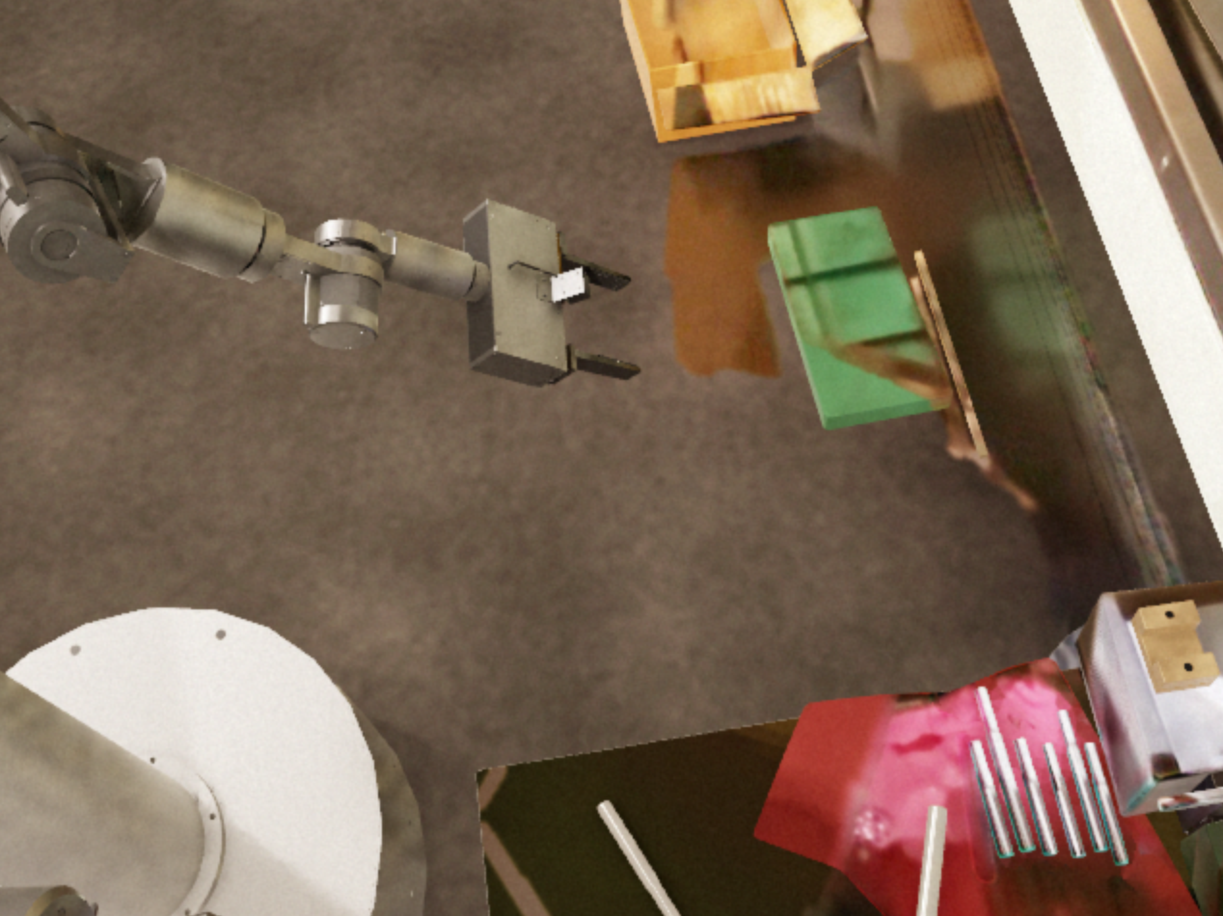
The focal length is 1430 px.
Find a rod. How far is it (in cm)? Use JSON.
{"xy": [932, 832], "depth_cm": 88.3}
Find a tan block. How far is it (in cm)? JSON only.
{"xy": [1177, 666], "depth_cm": 81.4}
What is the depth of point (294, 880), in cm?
138.6
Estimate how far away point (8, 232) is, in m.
0.94
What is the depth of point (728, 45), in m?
2.17
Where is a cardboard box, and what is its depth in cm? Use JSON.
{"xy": [732, 18], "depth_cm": 219.8}
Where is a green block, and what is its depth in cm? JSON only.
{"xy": [847, 330], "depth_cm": 167.5}
